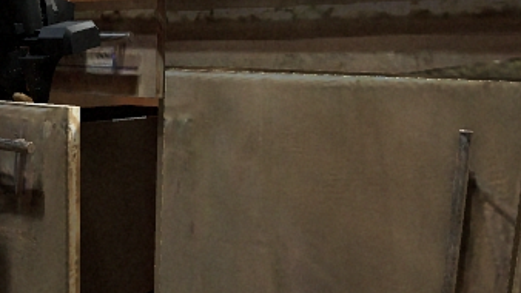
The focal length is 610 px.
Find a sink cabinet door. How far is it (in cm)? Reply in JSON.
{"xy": [289, 256], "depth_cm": 69.2}
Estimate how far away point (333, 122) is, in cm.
64.2
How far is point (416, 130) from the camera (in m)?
0.60
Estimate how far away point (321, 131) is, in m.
0.65
